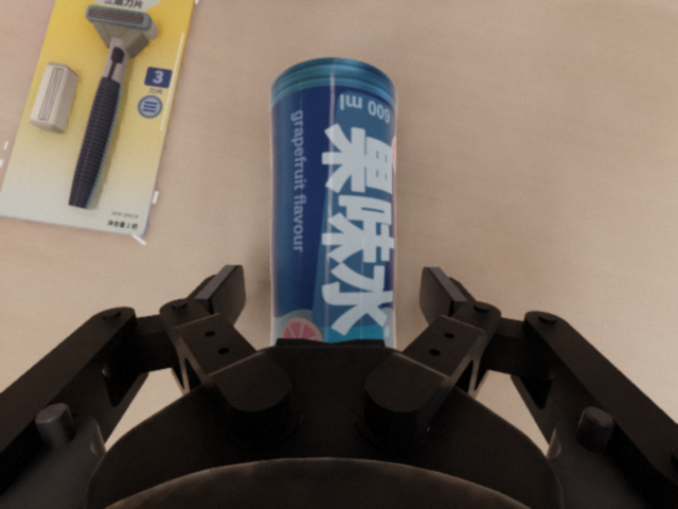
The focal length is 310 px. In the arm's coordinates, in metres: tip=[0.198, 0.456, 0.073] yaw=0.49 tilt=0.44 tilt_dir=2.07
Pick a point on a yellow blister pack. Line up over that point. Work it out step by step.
Yellow blister pack: at (57, 178)
Where the gripper would land: (333, 280)
Gap right in the image ≈ -0.173 m
Gap up in the image ≈ 0.062 m
Image right, in the arm's axes = (cos(yaw), sin(yaw)) = (cos(0.49), sin(0.49)) = (0.882, 0.471)
Image up, in the arm's axes = (-sin(yaw), cos(yaw)) = (-0.471, 0.882)
Move = gap right × image right + gap up × image up = -0.173 × (0.882, 0.471) + 0.062 × (-0.471, 0.882) = (-0.182, -0.027) m
Target = tip + move = (0.198, 0.456) + (-0.182, -0.027) = (0.016, 0.429) m
Length of the move = √((-0.182)² + (-0.027)²) = 0.184 m
Lined up before the move (within 0.02 m)? 0.184 ≥ 0.02, so no
